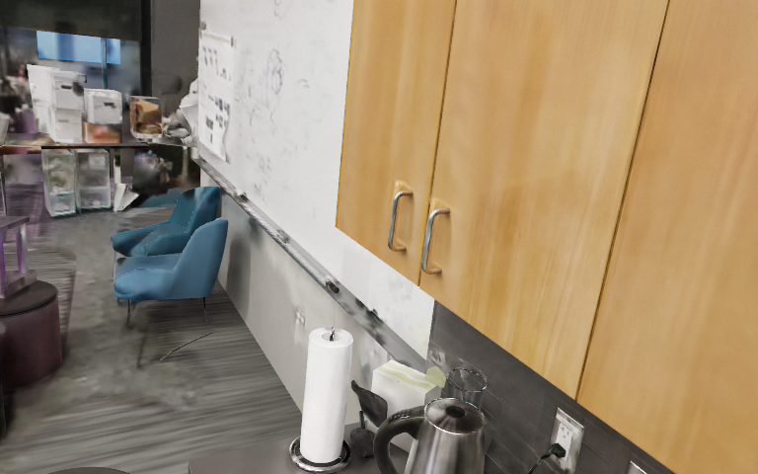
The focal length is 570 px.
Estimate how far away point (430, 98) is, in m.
0.880
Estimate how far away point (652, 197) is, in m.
0.553
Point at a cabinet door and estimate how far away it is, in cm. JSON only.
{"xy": [407, 63], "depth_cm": 93.6}
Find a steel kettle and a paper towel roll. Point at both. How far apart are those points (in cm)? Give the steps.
Steel kettle: pixel (470, 434), depth ≈ 102.6 cm
Paper towel roll: pixel (333, 382), depth ≈ 118.3 cm
Offset in the image plane ≈ 26.5 cm
Depth offset = 118.3 - 102.6 = 15.7 cm
Straight-line distance = √(offset in the image plane² + depth offset²) = √(26.5² + 15.7²) = 30.8 cm
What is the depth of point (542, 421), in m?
1.118
